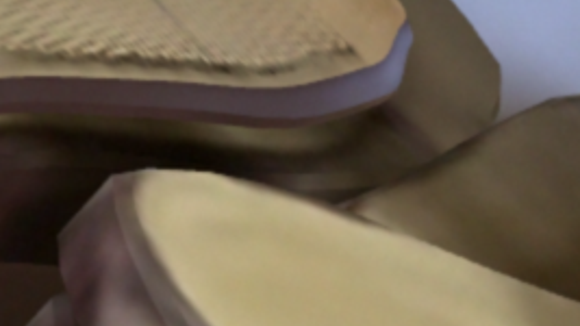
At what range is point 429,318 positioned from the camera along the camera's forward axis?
0.638m

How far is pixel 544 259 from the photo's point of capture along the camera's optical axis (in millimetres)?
702

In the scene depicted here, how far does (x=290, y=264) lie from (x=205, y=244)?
0.016 meters

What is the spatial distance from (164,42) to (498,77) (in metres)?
0.123

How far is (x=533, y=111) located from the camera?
0.740 m

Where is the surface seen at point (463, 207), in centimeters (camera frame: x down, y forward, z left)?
(0.6, 69.8, -2.1)

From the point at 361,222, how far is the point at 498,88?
0.190 meters

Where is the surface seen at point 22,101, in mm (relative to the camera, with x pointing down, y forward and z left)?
(-8, 688, 33)

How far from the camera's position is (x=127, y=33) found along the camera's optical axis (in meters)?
0.717

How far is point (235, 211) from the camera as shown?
622 mm

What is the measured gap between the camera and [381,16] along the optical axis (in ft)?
2.626

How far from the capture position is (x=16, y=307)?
75.2 centimetres

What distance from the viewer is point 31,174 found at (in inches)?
27.47

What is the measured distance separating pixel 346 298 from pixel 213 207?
0.019m

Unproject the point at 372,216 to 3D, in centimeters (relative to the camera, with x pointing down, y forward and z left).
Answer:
(0.6, 67.8, -1.0)

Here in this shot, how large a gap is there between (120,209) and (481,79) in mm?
232

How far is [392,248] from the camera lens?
646 mm
